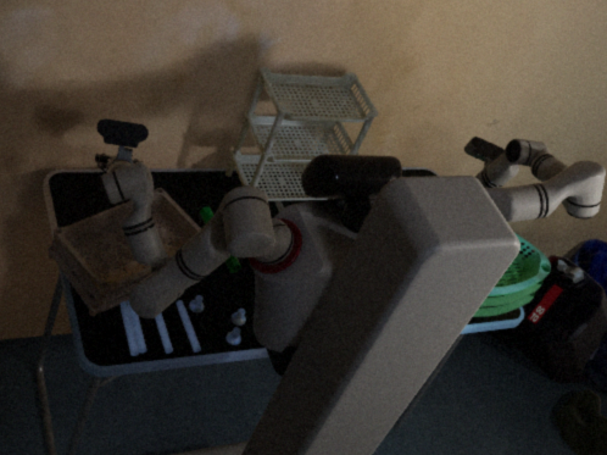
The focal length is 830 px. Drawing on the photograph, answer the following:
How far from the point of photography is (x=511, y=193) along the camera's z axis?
64.11 inches

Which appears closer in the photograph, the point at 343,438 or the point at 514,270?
the point at 343,438

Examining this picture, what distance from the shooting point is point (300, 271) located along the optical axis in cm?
146.4

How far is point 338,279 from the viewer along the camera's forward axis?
4.691 feet

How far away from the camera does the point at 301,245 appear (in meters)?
1.49

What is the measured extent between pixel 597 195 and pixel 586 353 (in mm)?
1567

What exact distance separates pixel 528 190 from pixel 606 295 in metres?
1.64

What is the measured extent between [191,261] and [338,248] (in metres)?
0.26

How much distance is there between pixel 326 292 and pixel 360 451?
390mm

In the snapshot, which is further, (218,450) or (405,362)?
(218,450)

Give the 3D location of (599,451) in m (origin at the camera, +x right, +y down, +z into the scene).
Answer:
(1.070, 0.811, 3.048)

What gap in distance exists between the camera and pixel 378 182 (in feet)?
4.99

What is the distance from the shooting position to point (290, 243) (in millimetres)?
1480

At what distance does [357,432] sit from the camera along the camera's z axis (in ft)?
5.25

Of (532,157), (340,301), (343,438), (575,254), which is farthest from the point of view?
(575,254)

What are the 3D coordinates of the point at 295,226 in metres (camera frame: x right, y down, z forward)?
(-0.014, -0.002, 1.505)

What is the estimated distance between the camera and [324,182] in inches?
58.62
